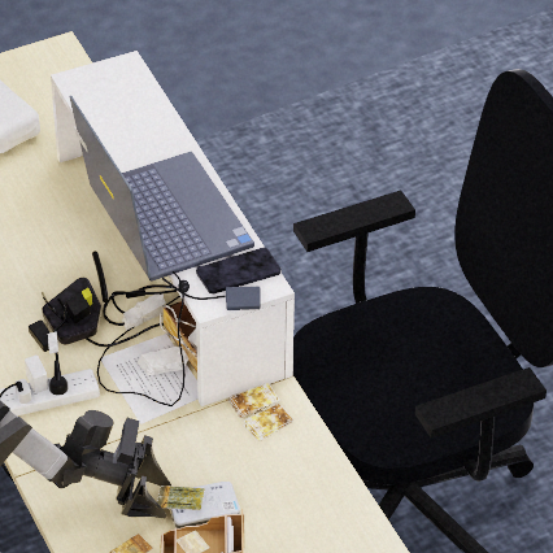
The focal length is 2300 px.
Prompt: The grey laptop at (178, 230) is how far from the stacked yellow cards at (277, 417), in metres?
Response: 0.42 metres

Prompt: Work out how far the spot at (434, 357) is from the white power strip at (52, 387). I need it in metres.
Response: 0.92 metres

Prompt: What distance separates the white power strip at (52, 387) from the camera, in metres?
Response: 4.51 metres

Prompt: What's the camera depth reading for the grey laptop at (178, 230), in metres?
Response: 4.52 metres

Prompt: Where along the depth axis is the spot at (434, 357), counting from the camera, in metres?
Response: 4.99 metres

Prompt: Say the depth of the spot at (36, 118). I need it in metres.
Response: 5.06 metres

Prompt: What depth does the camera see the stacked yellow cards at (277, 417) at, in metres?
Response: 4.51 metres

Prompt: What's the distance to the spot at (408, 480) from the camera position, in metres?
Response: 4.80 metres

